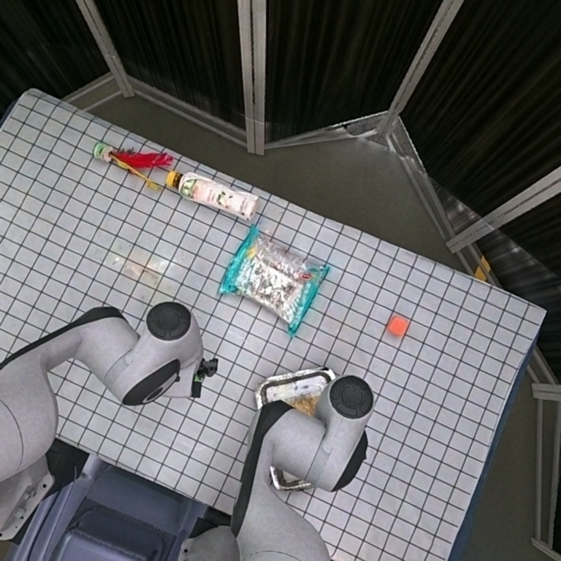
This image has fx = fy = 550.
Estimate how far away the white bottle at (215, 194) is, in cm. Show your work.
Actual size ≈ 20.5 cm
Edge pixels: (173, 179), (256, 209)
Size in pixels = √((256 − 173)² + (209 − 179)²) = 88 px
Distance = focal length × actual size ÷ size in pixels = 550 × 20.5 ÷ 88 = 128.1 cm
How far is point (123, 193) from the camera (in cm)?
132.4
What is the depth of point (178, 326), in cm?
86.4
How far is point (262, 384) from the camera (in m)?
1.25
